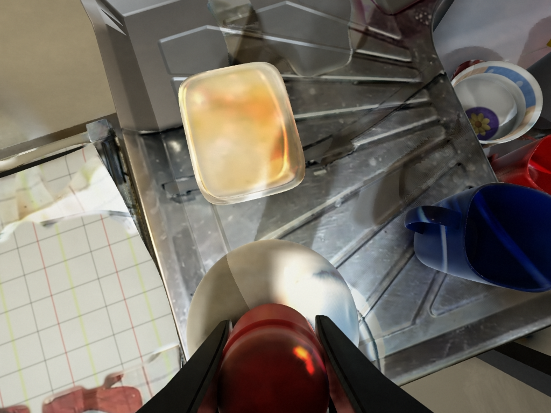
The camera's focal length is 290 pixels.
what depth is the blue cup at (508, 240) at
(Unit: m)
It's 0.281m away.
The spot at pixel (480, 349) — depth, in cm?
The spot at pixel (480, 349) sits about 30.0cm away.
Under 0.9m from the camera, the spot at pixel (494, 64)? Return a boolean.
true
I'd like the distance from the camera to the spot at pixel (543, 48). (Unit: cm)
It's about 51.6cm away.
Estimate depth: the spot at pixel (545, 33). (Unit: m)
That's 0.520m.
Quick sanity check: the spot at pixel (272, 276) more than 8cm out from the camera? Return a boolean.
true
